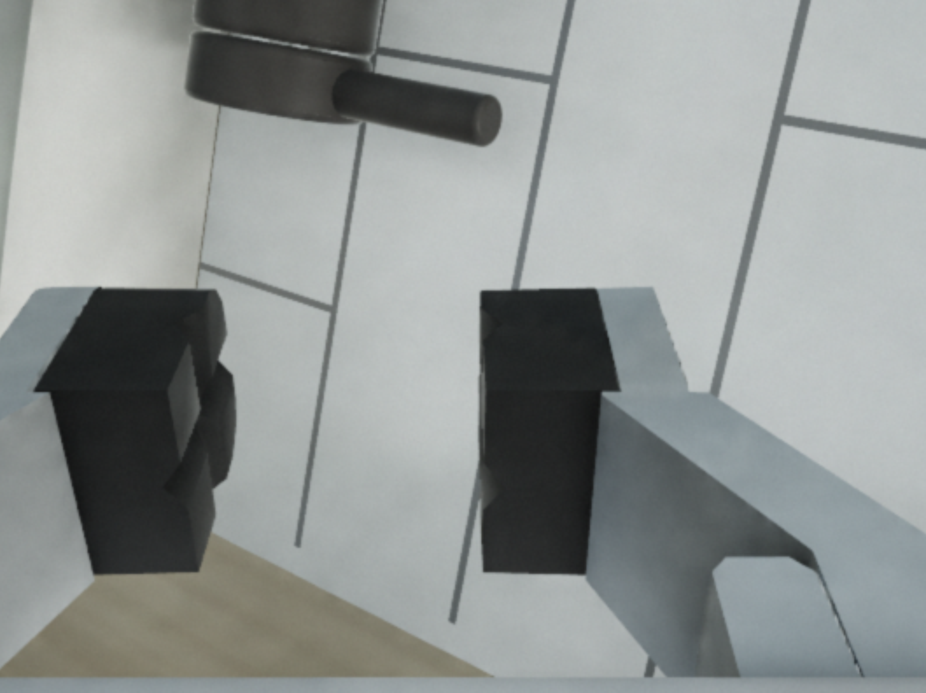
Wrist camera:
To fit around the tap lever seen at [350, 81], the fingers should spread 1.0 cm.
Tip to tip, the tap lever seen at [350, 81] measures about 5.0 cm.
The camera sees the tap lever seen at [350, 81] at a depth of 15.2 cm.
